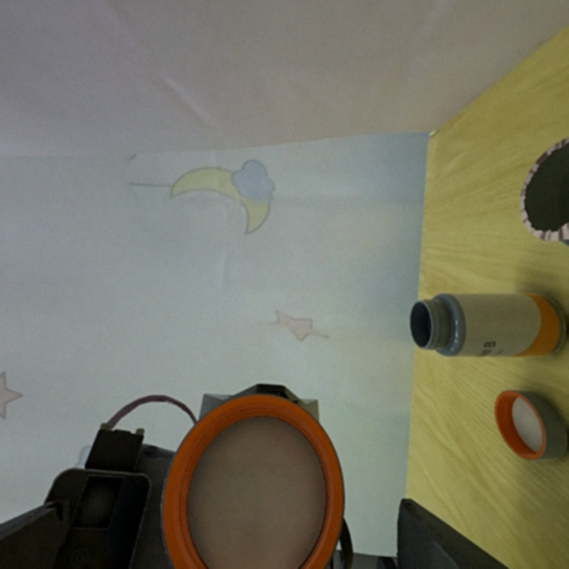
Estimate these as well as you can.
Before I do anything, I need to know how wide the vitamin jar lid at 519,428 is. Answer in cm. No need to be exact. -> Approx. 5 cm
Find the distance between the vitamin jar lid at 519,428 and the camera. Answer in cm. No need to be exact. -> Approx. 24 cm
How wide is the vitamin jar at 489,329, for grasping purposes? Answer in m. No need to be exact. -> Approx. 0.05 m
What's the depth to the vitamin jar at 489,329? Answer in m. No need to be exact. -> Approx. 0.20 m
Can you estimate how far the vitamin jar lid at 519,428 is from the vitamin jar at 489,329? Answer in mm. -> Approx. 111 mm
